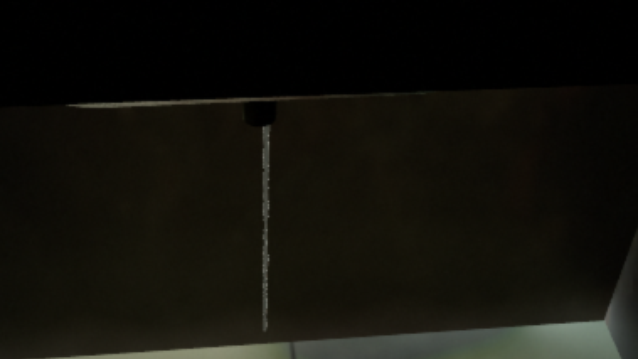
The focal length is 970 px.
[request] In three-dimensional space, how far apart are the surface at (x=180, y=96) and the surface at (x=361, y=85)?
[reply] roughly 4.8 in
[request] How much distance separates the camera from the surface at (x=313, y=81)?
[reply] About 25.7 in from the camera.
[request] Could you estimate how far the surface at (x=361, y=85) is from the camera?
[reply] 26.0 in.
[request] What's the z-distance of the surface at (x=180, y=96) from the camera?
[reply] It's about 25.6 in away.
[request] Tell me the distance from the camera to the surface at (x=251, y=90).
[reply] Maybe 25.7 in.
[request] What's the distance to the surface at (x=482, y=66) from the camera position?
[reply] Roughly 26.1 in from the viewpoint.
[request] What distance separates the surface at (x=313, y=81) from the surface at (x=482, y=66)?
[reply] That's roughly 4.5 in.
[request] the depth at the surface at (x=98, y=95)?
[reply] Close to 25.2 in.
